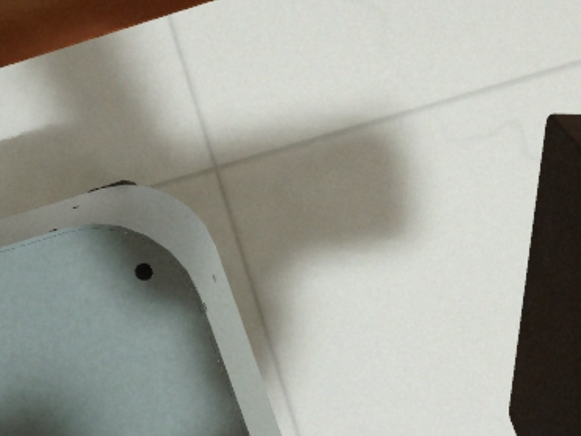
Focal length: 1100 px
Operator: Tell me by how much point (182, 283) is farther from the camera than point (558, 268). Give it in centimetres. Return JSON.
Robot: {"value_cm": 66.0}
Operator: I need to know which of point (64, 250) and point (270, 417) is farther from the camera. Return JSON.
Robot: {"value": "point (270, 417)"}
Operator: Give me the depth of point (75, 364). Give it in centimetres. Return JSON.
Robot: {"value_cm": 75.9}
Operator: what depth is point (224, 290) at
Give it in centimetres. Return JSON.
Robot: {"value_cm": 85.9}
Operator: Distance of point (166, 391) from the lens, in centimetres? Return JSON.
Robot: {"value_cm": 76.2}
